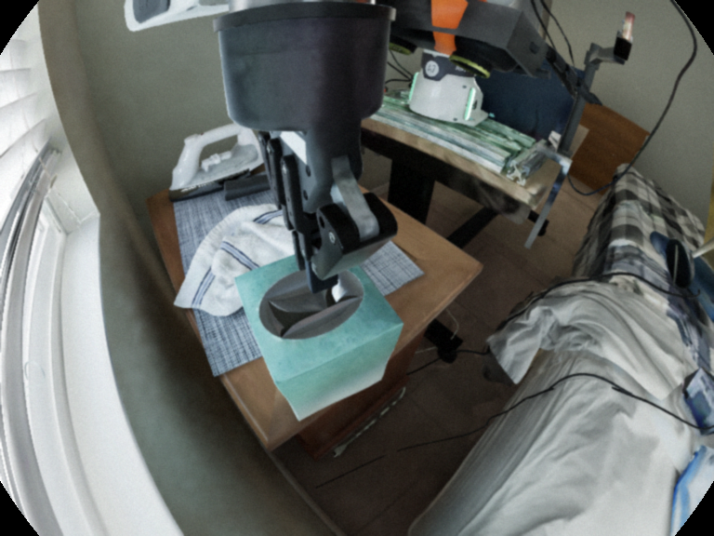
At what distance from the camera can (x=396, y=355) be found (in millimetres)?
558

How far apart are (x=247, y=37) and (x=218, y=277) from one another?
0.341m

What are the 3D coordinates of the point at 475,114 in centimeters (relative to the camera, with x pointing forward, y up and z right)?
(58.1, 36.8, 28.5)

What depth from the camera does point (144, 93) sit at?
22.73 inches

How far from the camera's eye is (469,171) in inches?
20.85

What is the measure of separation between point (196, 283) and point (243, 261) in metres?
0.083

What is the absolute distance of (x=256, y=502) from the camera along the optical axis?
29.4 centimetres

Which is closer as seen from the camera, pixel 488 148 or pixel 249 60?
pixel 249 60

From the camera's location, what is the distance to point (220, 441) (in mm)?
374

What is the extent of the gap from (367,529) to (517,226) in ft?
5.576

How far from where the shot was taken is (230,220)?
1.538 ft

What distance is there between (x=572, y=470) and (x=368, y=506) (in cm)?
65.8

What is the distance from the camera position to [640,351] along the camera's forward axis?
0.965ft

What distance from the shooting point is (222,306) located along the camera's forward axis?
36.2 centimetres

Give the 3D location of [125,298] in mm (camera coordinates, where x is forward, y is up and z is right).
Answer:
(323, -44, -341)

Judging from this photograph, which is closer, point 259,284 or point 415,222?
point 259,284

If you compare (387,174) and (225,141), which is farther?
(387,174)
